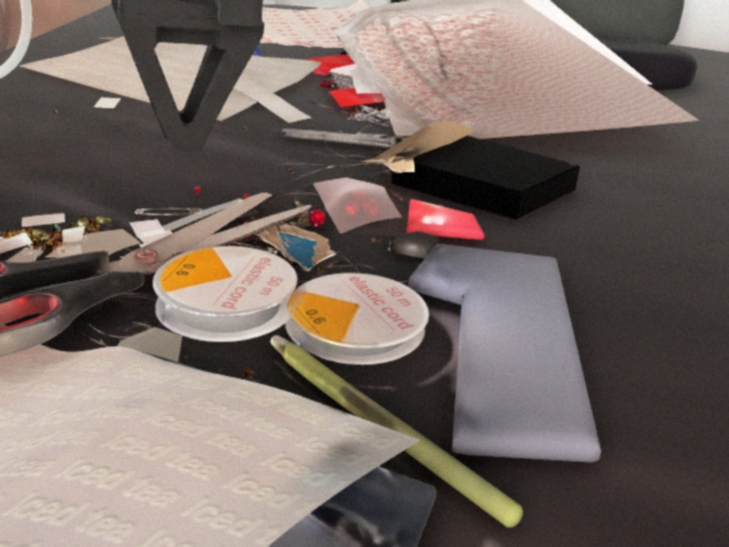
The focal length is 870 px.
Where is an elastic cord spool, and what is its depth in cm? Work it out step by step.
Location: (370, 303)
Opposite edges: (288, 311), (424, 326)
Span in the image = √((424 − 288)² + (326 − 311)²) = 137 px
True span ≈ 6.0 cm
Distance from the camera = focal length × true span ÷ span in the image = 870 × 6.0 ÷ 137 = 38.1 cm
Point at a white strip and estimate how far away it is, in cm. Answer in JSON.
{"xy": [283, 113], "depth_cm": 63.4}
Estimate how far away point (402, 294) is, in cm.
39.8
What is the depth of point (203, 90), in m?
0.462
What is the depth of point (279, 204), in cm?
50.4
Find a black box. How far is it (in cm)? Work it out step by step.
Location: (491, 174)
Opposite edges: (394, 144), (567, 194)
Span in the image = √((567 − 394)² + (194 − 144)²) = 180 px
True span ≈ 11.2 cm
Distance from the camera = focal length × true span ÷ span in the image = 870 × 11.2 ÷ 180 = 54.1 cm
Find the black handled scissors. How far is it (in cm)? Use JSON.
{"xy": [60, 295], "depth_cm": 36.3}
